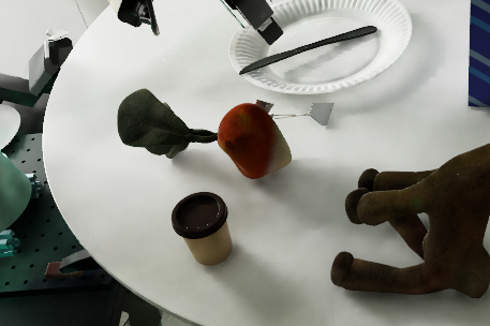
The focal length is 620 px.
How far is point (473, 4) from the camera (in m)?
0.571
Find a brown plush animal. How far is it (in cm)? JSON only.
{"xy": [456, 204], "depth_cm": 46.4}
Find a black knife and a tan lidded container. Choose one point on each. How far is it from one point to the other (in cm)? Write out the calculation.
Black knife: at (361, 30), depth ≈ 77.8 cm
Tan lidded container: at (217, 250), depth ≈ 57.0 cm
Offset across the image ≈ 31.8 cm
Depth offset = 77.8 - 57.0 = 20.8 cm
Total distance = sqrt(offset across the image^2 + depth offset^2) = sqrt(31.8^2 + 20.8^2) = 38.0 cm
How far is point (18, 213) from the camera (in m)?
0.811
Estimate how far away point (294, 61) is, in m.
0.767
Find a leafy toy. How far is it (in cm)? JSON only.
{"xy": [238, 133], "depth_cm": 59.3}
